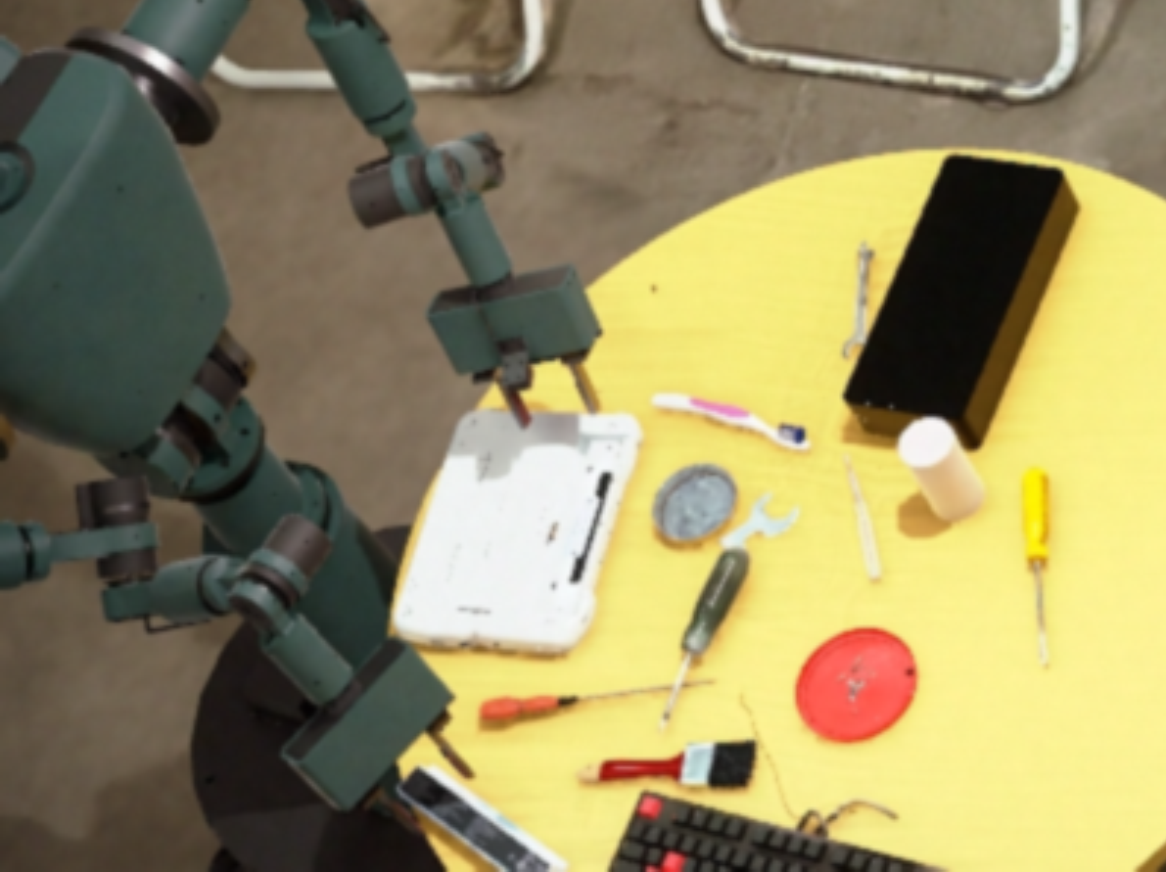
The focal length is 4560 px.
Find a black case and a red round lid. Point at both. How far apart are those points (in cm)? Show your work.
Black case: at (950, 342), depth ≈ 442.0 cm
Red round lid: at (829, 694), depth ≈ 430.9 cm
Offset across the image ≈ 35.2 cm
Depth offset = 442.0 − 430.9 = 11.1 cm
Straight-line distance = √(offset across the image² + depth offset²) = √(35.2² + 11.1²) = 36.9 cm
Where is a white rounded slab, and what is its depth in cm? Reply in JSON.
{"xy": [503, 500], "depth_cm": 453.4}
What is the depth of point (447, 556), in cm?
451.7
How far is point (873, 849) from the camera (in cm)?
419.9
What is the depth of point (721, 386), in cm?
456.3
